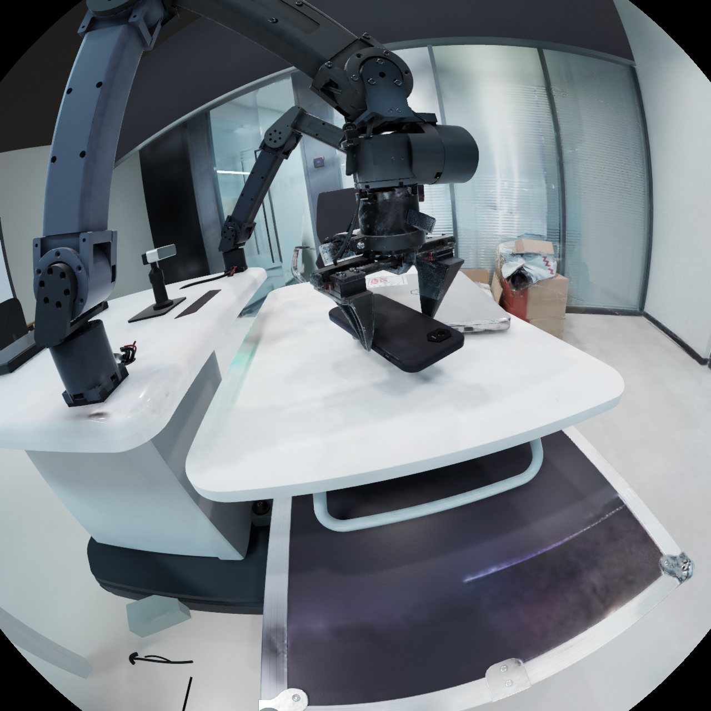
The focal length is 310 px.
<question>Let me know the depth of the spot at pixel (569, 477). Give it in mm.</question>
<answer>354mm from the camera.</answer>
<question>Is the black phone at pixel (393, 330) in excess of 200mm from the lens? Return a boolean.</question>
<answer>True</answer>
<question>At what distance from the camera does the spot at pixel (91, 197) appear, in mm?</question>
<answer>Looks like 153mm.</answer>
